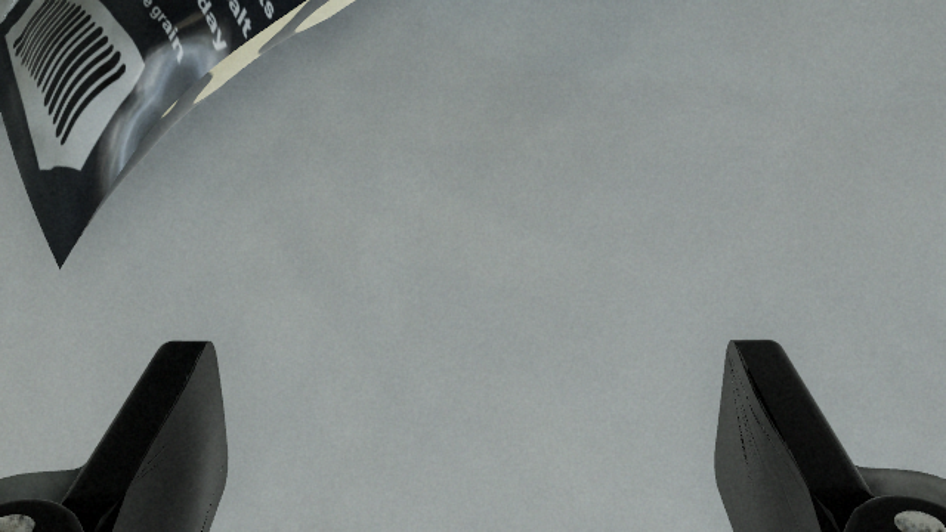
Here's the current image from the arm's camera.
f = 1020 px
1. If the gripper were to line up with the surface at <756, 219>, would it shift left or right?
right
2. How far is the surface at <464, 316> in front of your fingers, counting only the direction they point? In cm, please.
roughly 5.8 cm
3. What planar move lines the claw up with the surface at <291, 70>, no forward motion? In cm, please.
left: 3.6 cm, up: 2.7 cm
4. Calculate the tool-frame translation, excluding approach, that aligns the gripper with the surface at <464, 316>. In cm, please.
left: 0.1 cm, down: 1.8 cm
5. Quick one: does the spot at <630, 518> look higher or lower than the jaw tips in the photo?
lower
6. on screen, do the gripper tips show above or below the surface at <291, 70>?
below
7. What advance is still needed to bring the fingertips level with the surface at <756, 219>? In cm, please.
roughly 5.8 cm
